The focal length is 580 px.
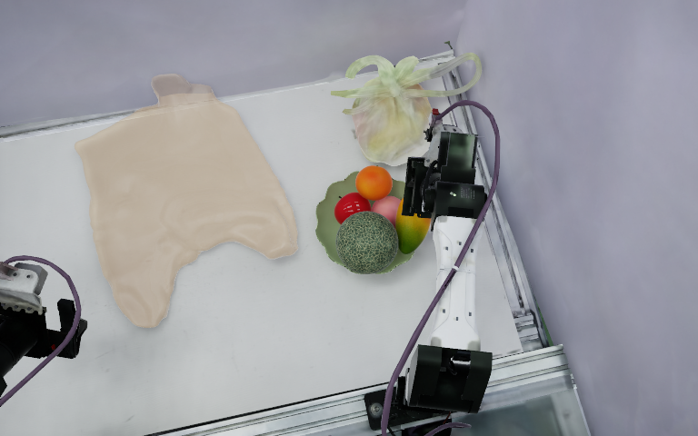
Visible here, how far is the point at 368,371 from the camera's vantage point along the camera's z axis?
3.778 ft

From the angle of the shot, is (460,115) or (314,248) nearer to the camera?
(314,248)

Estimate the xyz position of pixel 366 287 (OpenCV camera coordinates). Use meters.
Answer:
(0.037, 0.145, 1.205)

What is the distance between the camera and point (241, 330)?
1.18 meters

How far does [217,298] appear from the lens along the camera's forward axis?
1199 millimetres

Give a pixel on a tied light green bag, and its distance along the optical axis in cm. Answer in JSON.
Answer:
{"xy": [390, 97], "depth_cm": 121.9}

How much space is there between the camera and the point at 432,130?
37.38 inches

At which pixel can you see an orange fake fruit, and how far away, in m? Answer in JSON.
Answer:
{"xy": [377, 180], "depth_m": 1.150}

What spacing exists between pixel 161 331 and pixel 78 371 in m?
0.18

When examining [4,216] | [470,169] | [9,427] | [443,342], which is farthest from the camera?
[4,216]

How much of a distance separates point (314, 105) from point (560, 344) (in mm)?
745

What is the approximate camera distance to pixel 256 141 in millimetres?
1312

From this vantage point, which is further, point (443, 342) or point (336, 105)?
point (336, 105)

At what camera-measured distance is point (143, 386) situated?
1144mm

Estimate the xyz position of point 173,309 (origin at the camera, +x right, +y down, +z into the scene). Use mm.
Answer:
(-364, 189, 1192)

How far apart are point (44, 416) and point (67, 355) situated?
0.31m

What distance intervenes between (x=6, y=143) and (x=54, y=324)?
44.4cm

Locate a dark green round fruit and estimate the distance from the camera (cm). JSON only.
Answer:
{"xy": [363, 238], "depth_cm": 108.6}

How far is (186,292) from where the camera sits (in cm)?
120.3

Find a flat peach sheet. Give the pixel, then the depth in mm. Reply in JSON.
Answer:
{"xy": [154, 173], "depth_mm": 1234}

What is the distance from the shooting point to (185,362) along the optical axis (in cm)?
115.8
